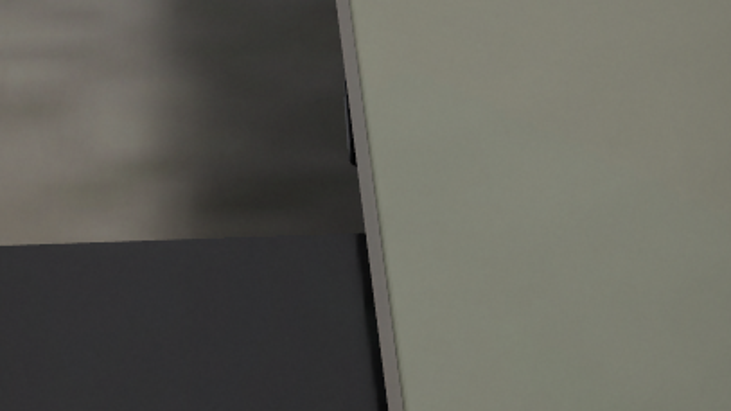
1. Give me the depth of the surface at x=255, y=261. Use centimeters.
~32 centimeters
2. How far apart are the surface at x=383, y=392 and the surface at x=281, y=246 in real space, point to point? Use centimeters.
~4 centimeters
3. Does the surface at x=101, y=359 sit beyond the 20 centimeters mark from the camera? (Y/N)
Y
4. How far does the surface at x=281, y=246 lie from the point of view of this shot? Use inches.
~12 inches
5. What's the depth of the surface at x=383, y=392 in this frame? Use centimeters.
~30 centimeters
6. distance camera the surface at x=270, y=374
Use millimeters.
~301 millimeters
